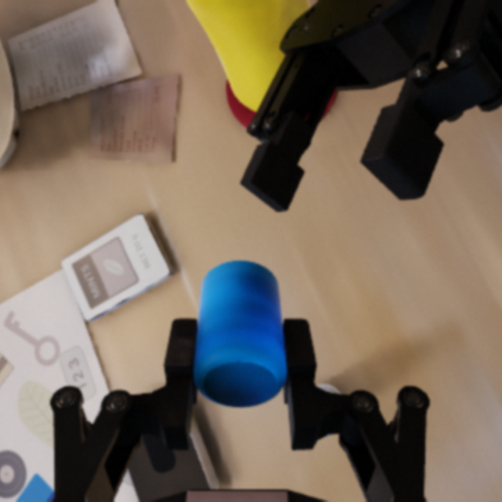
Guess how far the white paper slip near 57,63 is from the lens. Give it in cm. 43.3 cm
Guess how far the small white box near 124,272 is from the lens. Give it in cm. 38.7 cm
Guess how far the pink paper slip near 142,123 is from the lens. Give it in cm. 40.5 cm
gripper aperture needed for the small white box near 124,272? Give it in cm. 6.0 cm
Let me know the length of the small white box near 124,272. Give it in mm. 88 mm
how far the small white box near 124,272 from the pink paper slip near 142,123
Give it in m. 0.130 m
